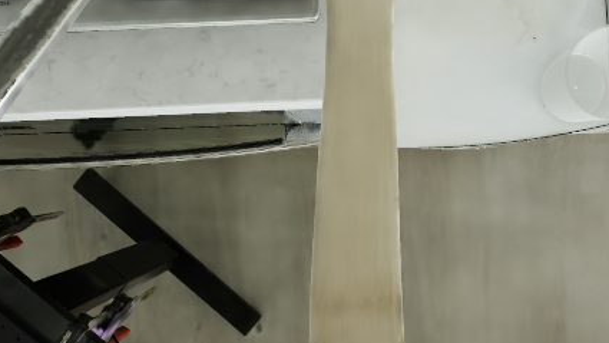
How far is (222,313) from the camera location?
1337 millimetres

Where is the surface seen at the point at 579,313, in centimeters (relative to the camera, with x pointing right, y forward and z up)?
(77.5, 129.3, -40.0)

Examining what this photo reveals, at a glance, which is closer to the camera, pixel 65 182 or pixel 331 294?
pixel 331 294

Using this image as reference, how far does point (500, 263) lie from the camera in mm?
1320

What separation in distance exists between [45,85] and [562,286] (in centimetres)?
132.5

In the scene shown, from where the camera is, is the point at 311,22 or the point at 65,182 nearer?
the point at 311,22

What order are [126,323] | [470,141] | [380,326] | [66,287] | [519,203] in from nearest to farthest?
[380,326] < [470,141] < [66,287] < [519,203] < [126,323]

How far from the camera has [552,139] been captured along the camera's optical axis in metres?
1.31

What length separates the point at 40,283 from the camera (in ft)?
2.76

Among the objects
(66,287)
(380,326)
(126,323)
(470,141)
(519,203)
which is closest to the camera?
(380,326)

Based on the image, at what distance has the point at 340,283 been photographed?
0.452ft

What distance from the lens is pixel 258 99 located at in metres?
0.45

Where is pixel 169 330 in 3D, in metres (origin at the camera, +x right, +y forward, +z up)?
(-0.379, 1.429, -0.454)

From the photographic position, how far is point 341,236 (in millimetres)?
143

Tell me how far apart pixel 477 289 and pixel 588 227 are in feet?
1.16

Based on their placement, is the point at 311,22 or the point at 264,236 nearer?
the point at 311,22

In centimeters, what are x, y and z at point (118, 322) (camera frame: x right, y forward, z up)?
(-27.3, 75.2, -22.4)

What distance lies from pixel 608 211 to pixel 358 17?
55.04 inches

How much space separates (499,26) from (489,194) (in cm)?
99.5

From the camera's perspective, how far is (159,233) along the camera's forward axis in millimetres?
1355

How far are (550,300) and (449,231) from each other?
349mm

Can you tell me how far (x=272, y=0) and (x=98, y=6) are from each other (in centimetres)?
15.1

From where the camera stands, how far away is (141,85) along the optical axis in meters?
0.46
